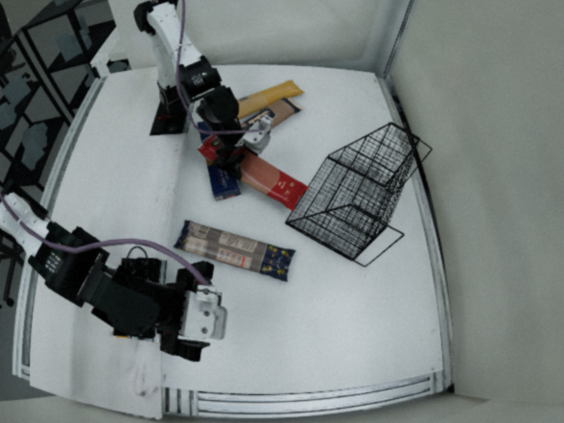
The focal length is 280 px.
> The point at 446,328 vs the black wire basket at 358,209, which is nearer the lens? Tell me briefly.
The black wire basket at 358,209 is closer.
> What's the distance to the point at 295,242 from the camera position? A rough figure will do. Tell me briefly.
The point at 295,242 sits about 71 cm away.
> Give the depth of the yellow pasta bag at 260,97 relative to the camera. A rough figure will do. Tell me briefly.
89 cm, roughly.
> What's the distance to the point at 130,219 from the camera position? A rough figure will do. Tell me briefly.
I'd say 70 cm.
> does the point at 263,186 exceed 50 cm in distance from the camera
yep
> How far is the yellow pasta bag at 260,97 from the black wire basket at 358,209? A rough figure will do. Tell me briefly.
Somewhere around 57 cm.
> How much farther away does the point at 376,91 sit than the point at 376,399? A rough figure will do. Tell me briefly.
Something like 44 cm.
